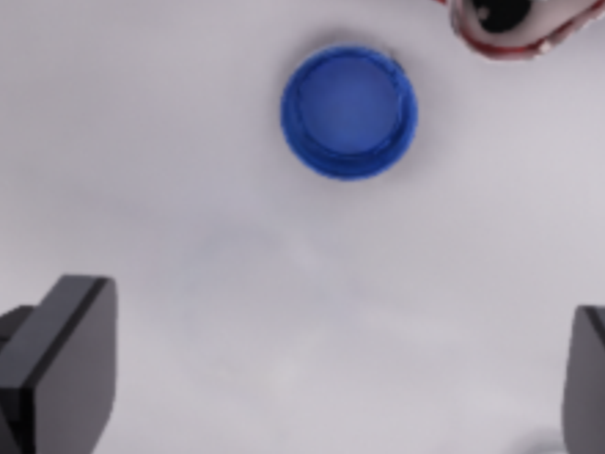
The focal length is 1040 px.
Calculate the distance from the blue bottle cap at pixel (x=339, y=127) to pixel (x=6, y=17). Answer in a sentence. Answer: The real-world distance between the blue bottle cap at pixel (x=339, y=127) and pixel (x=6, y=17) is approximately 10.1cm.
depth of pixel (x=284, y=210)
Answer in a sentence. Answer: From where the picture was taken, pixel (x=284, y=210) is about 32.0cm away.
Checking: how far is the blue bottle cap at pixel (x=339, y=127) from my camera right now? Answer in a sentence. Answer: The z-distance from the camera to the blue bottle cap at pixel (x=339, y=127) is 30.8cm.
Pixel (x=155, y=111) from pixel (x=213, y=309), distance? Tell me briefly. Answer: Straight-line distance, pixel (x=155, y=111) to pixel (x=213, y=309): 6.5cm.
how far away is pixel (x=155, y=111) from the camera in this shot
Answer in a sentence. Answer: The distance between the lens and pixel (x=155, y=111) is 31.2cm.
